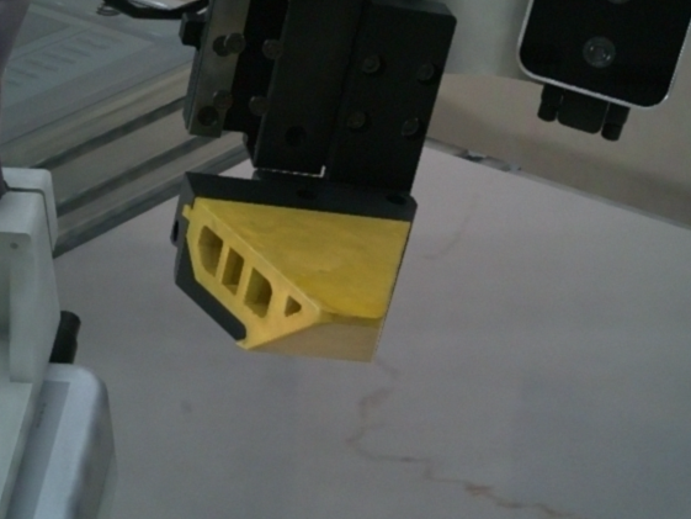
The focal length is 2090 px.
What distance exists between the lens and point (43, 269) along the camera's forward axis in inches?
13.79

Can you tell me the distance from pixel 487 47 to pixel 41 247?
0.247 meters

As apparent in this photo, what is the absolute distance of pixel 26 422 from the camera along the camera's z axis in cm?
34.3

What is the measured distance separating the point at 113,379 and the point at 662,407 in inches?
6.85

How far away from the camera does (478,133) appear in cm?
89.8

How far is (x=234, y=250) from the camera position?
515 mm

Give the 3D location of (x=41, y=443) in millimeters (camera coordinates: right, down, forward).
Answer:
(-50, 30, 345)

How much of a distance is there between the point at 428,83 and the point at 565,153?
0.334m

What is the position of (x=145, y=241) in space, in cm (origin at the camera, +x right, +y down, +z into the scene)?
(-7.2, -0.7, 74.9)

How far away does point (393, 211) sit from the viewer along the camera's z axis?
1.795 ft

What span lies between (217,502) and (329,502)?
32 mm

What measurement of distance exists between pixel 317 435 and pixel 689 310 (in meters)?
0.156

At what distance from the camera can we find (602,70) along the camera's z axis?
1.783ft

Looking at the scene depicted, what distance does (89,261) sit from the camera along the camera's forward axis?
73.3 centimetres

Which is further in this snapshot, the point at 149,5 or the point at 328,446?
the point at 149,5

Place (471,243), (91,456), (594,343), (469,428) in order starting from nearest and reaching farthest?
1. (91,456)
2. (469,428)
3. (594,343)
4. (471,243)

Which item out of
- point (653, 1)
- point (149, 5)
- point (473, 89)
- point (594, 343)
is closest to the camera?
point (653, 1)

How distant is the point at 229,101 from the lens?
21.20 inches

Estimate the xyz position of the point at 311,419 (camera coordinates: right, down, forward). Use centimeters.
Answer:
(-1.1, 5.0, 64.6)

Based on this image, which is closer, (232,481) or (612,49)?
(612,49)

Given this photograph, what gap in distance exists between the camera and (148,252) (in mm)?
742

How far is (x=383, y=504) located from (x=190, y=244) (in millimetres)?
119

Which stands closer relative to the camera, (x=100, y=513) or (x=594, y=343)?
(x=100, y=513)
